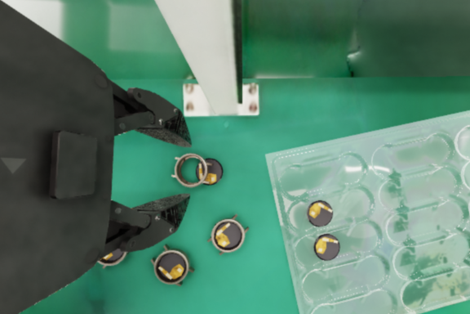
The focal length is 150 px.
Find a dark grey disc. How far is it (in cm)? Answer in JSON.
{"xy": [331, 248], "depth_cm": 20.9}
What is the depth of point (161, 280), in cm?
19.6
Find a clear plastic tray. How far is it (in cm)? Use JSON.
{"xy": [415, 253], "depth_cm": 21.7}
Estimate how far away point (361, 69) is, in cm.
22.1
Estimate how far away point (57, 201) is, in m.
0.047
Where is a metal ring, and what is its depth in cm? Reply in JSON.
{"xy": [189, 154], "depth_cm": 19.7}
